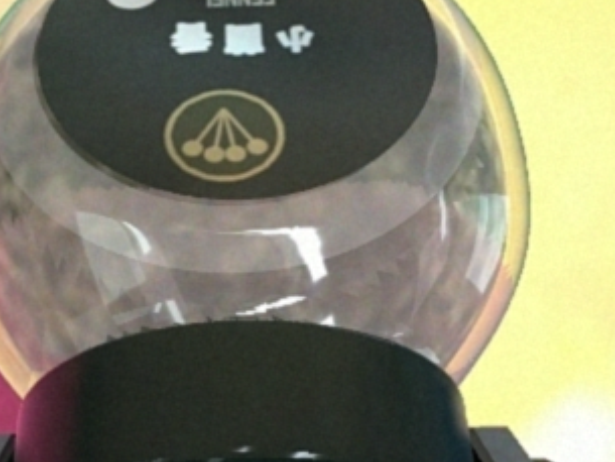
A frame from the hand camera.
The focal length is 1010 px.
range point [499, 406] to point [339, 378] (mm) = 182
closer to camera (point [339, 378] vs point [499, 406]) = point [339, 378]
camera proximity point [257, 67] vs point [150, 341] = point [150, 341]
